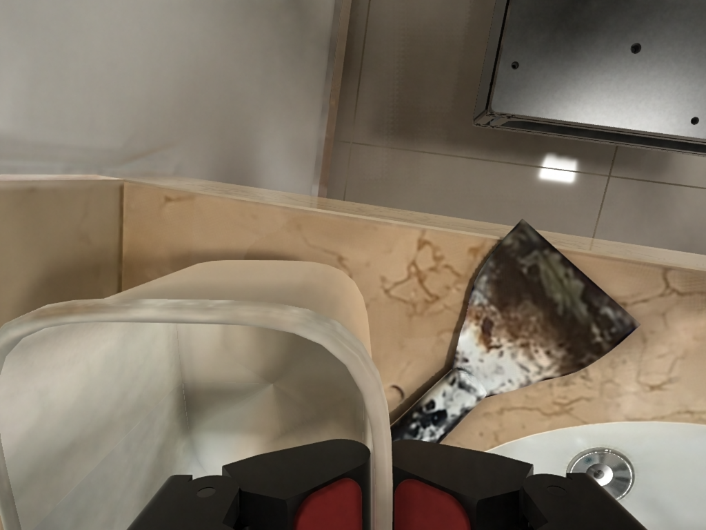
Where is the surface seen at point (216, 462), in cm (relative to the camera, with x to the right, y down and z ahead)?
(-8.7, 12.5, 27.4)

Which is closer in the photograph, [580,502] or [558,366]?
[580,502]

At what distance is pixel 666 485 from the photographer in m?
0.43

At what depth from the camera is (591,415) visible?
28.0 centimetres

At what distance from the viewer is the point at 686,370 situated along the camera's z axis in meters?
0.27

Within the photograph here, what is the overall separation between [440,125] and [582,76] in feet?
1.46

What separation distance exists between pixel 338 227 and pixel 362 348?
15.5cm

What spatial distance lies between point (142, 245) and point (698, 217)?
113.0cm

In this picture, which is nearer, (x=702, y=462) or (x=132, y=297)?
(x=132, y=297)

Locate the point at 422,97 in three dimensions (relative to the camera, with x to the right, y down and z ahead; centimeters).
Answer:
(15.8, -38.1, 98.4)

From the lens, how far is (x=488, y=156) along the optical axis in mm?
990

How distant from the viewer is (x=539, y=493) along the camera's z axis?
142 millimetres

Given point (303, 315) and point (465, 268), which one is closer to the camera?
point (303, 315)

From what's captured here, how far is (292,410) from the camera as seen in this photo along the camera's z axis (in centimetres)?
26.1

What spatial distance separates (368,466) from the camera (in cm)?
16.9

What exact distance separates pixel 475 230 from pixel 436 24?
0.84 meters

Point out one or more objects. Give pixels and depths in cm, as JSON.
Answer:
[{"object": "putty knife", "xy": [538, 310], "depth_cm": 26.8}]

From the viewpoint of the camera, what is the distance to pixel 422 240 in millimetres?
272
